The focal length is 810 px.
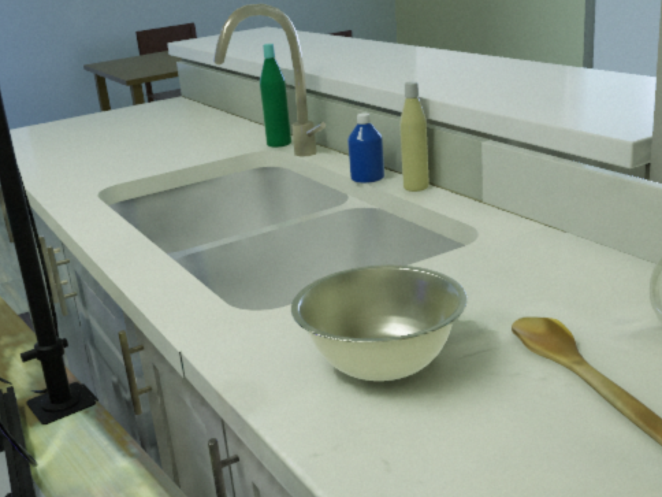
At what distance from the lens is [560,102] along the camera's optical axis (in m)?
1.363

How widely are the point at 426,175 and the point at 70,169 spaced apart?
2.870ft

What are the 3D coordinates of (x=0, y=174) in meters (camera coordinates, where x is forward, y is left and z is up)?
(1.049, 0.431, 0.097)

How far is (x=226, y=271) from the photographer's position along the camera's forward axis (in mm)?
1479

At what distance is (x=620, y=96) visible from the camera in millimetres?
1362

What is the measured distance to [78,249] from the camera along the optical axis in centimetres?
142.4

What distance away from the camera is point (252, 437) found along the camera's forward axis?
86.1 centimetres

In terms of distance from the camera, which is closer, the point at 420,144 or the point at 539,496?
the point at 539,496

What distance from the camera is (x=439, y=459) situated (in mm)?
780

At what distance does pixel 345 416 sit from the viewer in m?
0.858

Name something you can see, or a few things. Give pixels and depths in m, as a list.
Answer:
- bowl (341, 311): 1.008 m
- yellow bottle (417, 181): 1.508 m
- wooden spoon (555, 344): 0.944 m

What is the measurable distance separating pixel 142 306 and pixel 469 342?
0.471 metres

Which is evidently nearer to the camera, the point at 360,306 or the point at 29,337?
the point at 360,306

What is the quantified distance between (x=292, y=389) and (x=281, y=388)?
0.013m

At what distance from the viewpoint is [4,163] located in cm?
104.2

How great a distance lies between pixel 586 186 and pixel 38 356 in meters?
0.835

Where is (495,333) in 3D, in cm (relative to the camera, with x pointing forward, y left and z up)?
(99.8, -20.2, -10.4)

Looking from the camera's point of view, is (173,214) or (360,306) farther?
(173,214)
